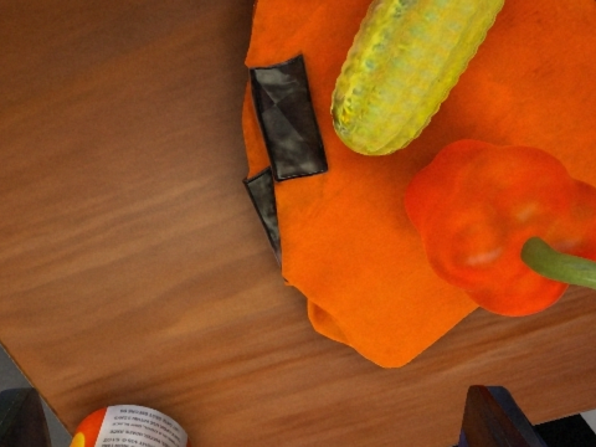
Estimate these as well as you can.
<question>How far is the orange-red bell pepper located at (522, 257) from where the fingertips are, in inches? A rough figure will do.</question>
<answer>approx. 3 in</answer>
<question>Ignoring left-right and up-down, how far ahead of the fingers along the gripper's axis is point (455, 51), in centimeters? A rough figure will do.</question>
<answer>approx. 5 cm</answer>
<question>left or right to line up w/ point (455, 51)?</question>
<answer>right</answer>
